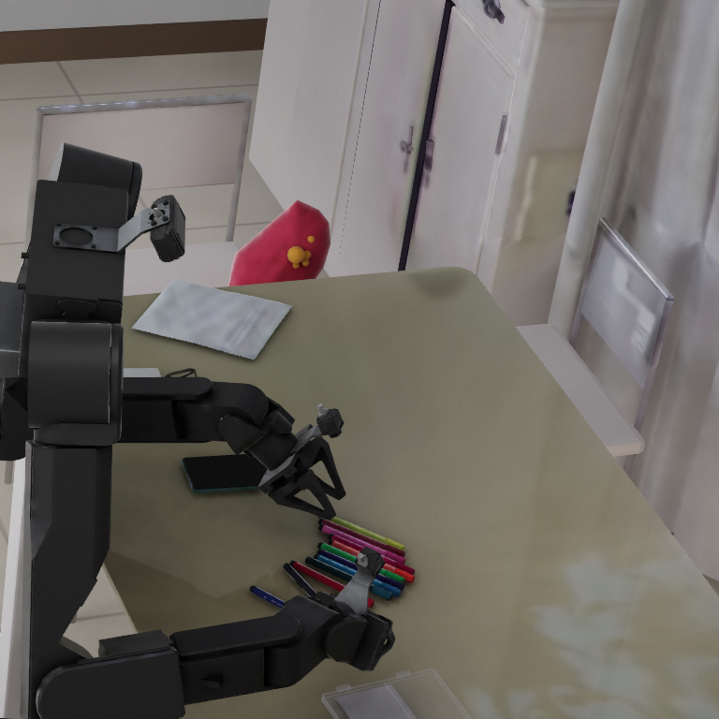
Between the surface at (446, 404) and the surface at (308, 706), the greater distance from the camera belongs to the surface at (446, 404).
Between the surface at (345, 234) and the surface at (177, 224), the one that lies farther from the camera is the surface at (345, 234).
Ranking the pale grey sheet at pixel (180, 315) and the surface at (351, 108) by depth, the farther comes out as the surface at (351, 108).
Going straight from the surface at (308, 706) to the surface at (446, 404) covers 0.7 m.
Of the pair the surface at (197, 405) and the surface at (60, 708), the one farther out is the surface at (197, 405).
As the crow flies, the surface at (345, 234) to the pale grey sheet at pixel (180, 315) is 1.5 m.
